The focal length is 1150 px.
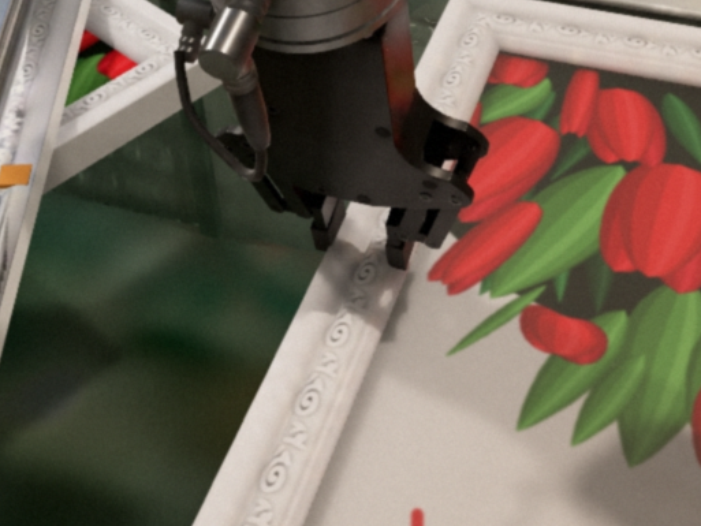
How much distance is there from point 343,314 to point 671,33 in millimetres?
226

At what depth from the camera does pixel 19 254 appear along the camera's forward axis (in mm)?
459

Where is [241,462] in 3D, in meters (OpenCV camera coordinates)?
(-0.035, 0.064, 0.371)

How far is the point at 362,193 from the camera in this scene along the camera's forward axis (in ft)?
1.264

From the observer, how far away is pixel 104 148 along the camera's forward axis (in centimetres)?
53.7

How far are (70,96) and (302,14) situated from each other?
30.4 cm

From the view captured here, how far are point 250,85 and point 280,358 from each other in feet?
0.503

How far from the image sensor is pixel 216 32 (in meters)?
0.252

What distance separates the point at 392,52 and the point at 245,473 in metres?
0.142

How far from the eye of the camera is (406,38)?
334 mm

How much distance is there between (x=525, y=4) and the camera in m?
0.545

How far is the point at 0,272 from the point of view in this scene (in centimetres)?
44.3

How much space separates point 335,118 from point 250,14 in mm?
95

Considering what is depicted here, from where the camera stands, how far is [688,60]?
0.518m

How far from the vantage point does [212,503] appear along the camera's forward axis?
0.361 metres

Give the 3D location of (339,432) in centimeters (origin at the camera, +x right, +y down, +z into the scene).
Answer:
(-0.4, 5.7, 39.1)

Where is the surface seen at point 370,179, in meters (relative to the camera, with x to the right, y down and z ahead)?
(0.007, -0.027, 0.375)

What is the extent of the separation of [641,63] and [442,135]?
0.187 metres
